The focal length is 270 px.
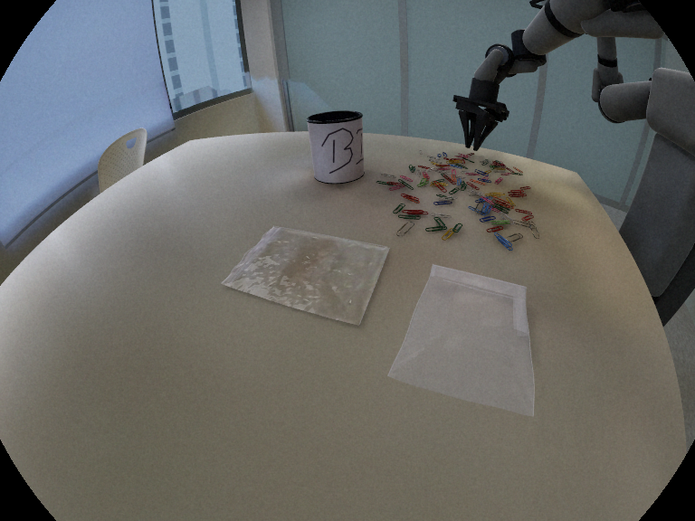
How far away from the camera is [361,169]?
40.2 centimetres

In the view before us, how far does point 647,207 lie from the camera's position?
0.270 metres

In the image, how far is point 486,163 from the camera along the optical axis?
44.7 centimetres

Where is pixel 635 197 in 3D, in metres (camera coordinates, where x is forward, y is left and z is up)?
(0.310, -0.588, 0.128)

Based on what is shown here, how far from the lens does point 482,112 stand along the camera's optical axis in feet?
1.310

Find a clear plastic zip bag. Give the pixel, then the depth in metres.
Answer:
(299,260), 0.265 metres

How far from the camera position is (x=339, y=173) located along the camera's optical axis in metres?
0.384

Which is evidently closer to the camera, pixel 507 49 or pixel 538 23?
pixel 538 23

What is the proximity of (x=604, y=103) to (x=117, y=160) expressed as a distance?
1.752m

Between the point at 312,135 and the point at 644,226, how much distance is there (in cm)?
62.7

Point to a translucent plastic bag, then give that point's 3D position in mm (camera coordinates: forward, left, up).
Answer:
(482,355), at (146, -84, -60)

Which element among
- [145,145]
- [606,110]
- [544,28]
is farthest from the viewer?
[145,145]

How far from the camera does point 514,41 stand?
294mm

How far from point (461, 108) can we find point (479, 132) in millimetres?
58

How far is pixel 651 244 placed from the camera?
258 mm

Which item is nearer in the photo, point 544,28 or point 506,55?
point 544,28

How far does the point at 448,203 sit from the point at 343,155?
162mm

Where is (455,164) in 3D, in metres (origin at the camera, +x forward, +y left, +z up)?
(0.440, -0.196, 0.175)

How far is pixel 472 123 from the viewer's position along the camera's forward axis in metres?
0.467

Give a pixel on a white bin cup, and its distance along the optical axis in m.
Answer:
[342, 129], 0.342 m
